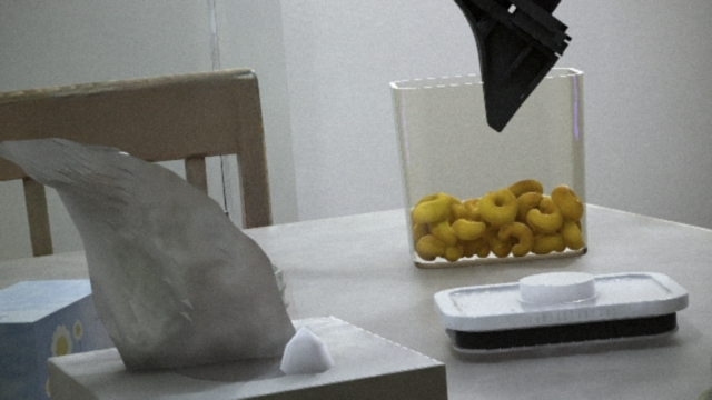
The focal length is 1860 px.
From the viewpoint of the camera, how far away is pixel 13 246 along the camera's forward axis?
3174 mm

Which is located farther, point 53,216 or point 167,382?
point 53,216

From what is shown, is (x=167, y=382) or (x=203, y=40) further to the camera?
(x=203, y=40)

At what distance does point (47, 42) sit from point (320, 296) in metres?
1.797

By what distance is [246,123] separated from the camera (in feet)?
7.194

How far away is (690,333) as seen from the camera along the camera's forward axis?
1.222m

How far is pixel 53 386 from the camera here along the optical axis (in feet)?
2.221

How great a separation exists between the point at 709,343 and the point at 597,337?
0.233 feet

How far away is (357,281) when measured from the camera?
4.963ft

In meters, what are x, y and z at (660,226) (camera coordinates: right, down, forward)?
(0.273, 0.023, 1.672)

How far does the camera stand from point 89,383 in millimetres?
634

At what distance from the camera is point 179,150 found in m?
2.181

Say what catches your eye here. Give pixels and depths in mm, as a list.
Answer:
- clear container [450,146]: 1520 mm
- white rectangular container lid [511,326]: 1177 mm

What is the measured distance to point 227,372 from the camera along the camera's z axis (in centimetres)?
63.3

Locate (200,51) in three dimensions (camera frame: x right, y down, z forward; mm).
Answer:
(-270, -258, 3233)

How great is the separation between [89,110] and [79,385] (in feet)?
5.095

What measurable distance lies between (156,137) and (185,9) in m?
1.072

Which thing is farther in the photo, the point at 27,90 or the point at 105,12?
the point at 105,12
